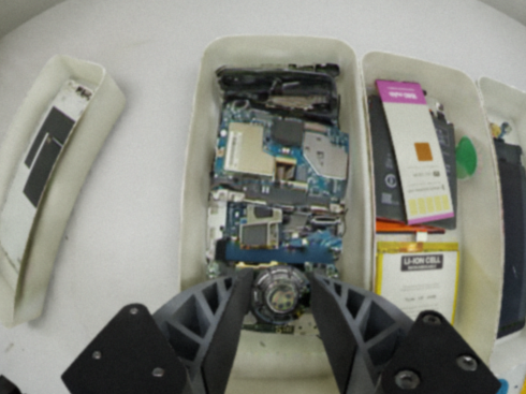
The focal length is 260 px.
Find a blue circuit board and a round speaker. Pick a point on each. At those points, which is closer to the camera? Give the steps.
Blue circuit board: pixel (315, 151), depth ≈ 13.6 cm
Round speaker: pixel (287, 303), depth ≈ 10.7 cm
Depths: 10.7 < 13.6
Closer to the camera: round speaker
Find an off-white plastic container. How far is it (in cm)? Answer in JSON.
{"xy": [20, 292], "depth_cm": 10.7}
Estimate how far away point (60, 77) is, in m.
0.15
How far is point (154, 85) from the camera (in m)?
0.17
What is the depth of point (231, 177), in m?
0.13
